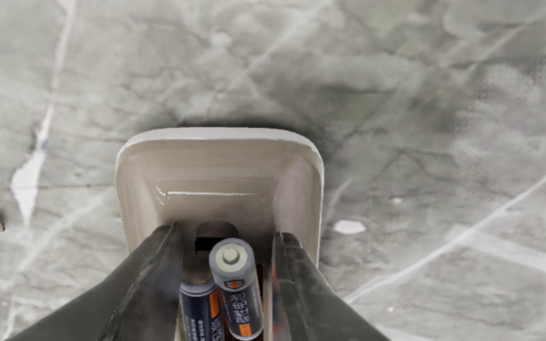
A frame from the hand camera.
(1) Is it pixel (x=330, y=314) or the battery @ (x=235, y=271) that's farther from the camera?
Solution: The battery @ (x=235, y=271).
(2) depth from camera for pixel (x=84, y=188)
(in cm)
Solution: 16.5 centimetres.
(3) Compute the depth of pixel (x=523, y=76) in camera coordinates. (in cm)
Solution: 14.4 centimetres.
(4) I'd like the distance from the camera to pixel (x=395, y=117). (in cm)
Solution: 15.1 centimetres.
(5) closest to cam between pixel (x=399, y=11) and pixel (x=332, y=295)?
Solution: Pixel (x=332, y=295).
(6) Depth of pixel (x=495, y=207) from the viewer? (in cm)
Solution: 16.8 centimetres.
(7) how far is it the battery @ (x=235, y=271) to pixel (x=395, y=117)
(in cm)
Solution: 5.4 centimetres.
